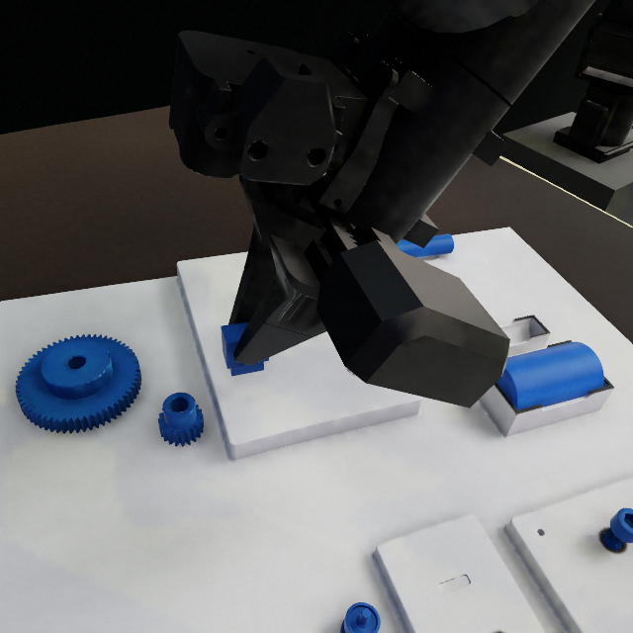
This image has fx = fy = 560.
The camera is separated from the spot at pixel (259, 408) by 0.288 m.
From where the picture was taken, the small blue gear at (182, 417) is about 0.273 m away.
The spot at pixel (613, 123) has a depth from the camera of 0.578 m.
The distance from the camera to the large blue cylinder at (533, 385) is 0.295 m.
Checking the spot at pixel (157, 308) against the spot at pixel (608, 8), the farther from the camera turns out to be the spot at pixel (608, 8).
